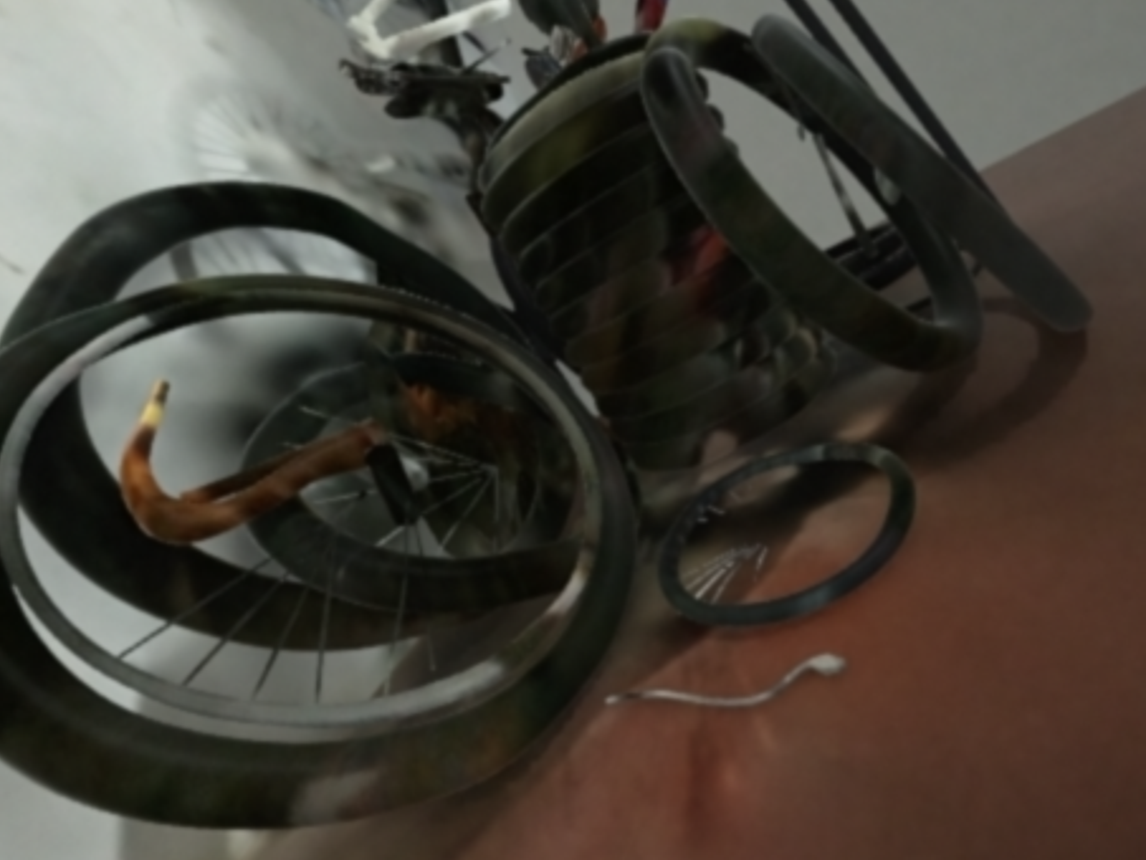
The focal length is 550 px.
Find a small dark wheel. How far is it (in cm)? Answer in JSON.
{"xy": [780, 605], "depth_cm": 48.5}
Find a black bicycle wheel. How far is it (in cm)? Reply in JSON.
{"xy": [72, 732], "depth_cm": 35.0}
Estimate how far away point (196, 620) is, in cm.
54.3
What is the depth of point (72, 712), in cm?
35.6
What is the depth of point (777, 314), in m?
0.88
